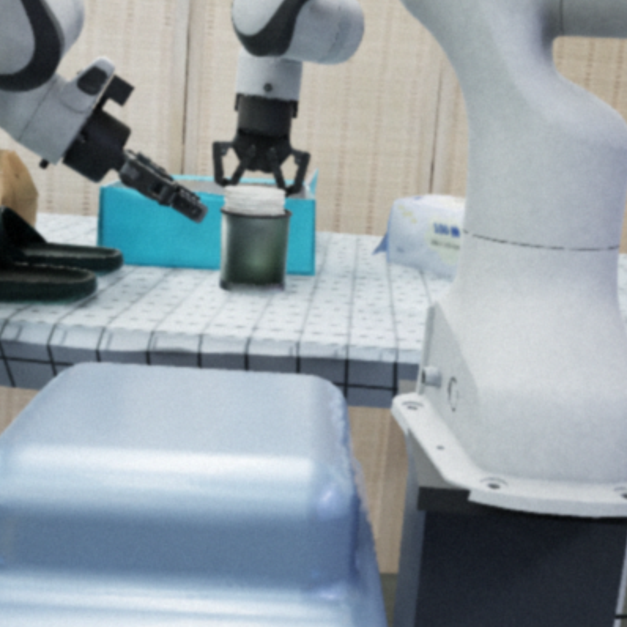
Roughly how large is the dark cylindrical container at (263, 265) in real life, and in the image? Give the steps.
Real size: about 9.4 cm
Edges: (252, 294), (256, 214)
Apparent size = sqrt((256 - 252)^2 + (294 - 214)^2) = 80 px
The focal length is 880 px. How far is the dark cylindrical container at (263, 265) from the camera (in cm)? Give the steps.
Distance from the camera = focal length * real size / apparent size = 880 * 9.4 / 80 = 103.4 cm
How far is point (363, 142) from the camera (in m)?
1.67
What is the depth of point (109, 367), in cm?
64.5
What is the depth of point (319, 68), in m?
1.63
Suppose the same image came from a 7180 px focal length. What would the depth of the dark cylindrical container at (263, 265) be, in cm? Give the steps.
Distance from the camera = focal length * real size / apparent size = 7180 * 9.4 / 80 = 843.6 cm
